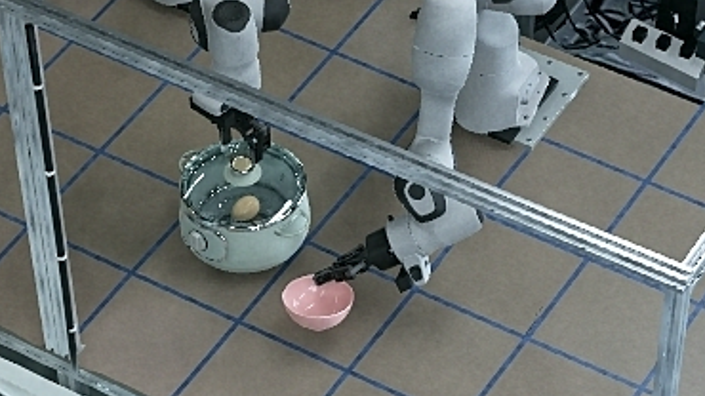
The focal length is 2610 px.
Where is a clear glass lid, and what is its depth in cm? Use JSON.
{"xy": [221, 172], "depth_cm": 493.5}
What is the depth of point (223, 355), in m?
4.86
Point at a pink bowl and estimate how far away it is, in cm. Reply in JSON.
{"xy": [298, 297], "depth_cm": 488.1}
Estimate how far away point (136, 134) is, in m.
5.24
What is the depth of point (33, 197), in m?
4.56
